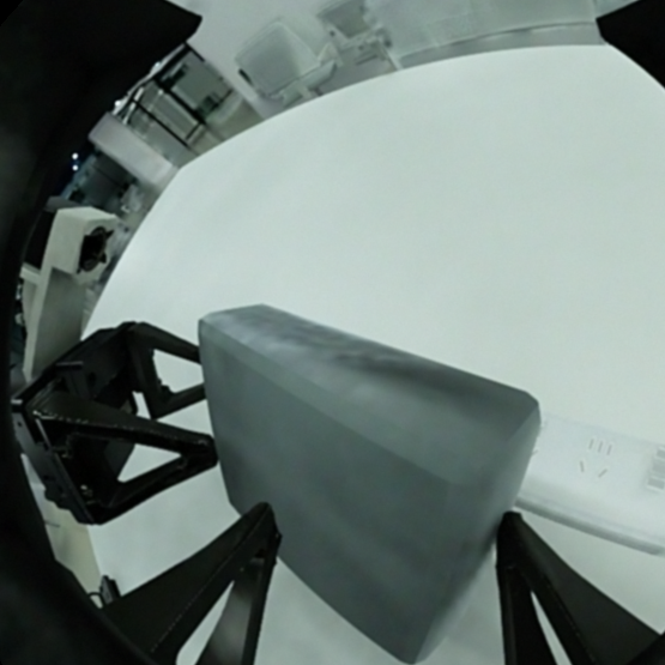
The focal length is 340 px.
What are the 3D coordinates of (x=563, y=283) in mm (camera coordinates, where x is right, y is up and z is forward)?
(167, 38, 209)

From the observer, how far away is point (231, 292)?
0.498 meters

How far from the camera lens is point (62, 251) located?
11.6cm

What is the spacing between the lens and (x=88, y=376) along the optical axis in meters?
0.143

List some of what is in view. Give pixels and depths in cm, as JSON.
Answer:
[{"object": "grey upright container", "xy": [352, 483], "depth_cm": 8.9}]

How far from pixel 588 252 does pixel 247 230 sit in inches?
20.13

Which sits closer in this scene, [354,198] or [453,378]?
[453,378]

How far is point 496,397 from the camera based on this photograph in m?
0.082

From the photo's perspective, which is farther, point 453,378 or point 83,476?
point 83,476

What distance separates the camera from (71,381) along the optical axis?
0.140 m

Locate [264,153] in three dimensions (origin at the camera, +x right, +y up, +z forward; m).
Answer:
(-0.175, 0.424, 0.740)

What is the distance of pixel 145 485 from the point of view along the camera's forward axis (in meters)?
0.124

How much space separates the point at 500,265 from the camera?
0.249m

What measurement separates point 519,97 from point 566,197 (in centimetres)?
20.9

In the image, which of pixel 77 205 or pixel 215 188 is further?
pixel 215 188

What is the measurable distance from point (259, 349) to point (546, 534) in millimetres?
192

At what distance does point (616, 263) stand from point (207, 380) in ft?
0.919

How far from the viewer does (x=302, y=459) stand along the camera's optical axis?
0.107 m
